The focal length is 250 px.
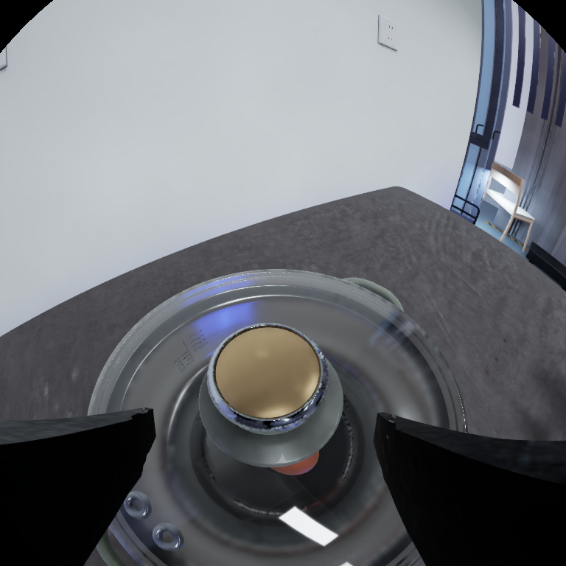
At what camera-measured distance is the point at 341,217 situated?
57.3cm

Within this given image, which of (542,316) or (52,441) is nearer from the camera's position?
(52,441)

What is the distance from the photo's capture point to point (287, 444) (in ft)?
0.28

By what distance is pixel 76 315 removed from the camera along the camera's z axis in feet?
1.12

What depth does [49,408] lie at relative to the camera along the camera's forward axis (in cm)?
21.1

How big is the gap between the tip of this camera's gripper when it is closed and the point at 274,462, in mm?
35

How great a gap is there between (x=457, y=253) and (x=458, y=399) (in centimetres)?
47.7

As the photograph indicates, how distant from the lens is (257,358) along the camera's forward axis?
8.9 cm

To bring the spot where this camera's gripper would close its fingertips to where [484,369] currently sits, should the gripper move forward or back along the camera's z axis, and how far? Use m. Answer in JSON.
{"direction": "forward", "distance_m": 0.203}

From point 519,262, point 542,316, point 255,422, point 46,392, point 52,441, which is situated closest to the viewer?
point 52,441

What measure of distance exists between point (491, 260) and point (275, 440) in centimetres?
63.7

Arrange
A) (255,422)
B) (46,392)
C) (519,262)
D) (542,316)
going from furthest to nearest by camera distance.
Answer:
(519,262)
(542,316)
(46,392)
(255,422)

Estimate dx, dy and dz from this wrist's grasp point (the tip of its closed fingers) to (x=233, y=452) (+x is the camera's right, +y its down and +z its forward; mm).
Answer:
(-14, 25, 24)

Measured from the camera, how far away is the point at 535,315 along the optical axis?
1.070 feet

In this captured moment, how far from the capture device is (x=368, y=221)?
561mm

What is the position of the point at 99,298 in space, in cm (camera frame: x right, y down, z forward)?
(-33.4, 2.8, 37.4)

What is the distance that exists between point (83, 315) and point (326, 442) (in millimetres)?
448

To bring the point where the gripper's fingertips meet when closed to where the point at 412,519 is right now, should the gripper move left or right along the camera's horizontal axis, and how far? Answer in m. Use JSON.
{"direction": "right", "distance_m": 0.034}

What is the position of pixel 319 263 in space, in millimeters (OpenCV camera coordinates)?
(64, -34, 439)

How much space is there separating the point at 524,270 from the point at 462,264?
0.781ft

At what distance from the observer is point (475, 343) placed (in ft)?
0.98

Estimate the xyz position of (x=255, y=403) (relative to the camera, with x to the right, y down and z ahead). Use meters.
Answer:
(-0.009, 0.040, 0.077)

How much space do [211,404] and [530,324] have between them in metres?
0.55

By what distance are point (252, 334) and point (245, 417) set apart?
3.4 centimetres

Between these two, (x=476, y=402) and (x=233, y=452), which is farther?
(x=476, y=402)

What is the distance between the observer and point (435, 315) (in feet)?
1.13
